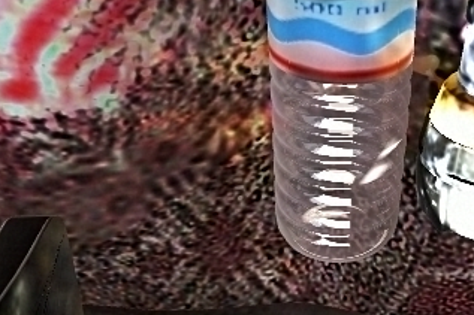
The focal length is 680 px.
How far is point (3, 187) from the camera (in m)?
0.277
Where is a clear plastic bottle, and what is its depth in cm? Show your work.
Location: (325, 187)
Edge pixels: (269, 68), (412, 68)
Size in the image = 412 - 269 = 143 px
Actual size ~ 5.8 cm
Depth = focal length * actual size / size in the image = 680 * 5.8 / 143 = 27.6 cm
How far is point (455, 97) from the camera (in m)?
0.273
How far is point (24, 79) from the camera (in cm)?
24.4
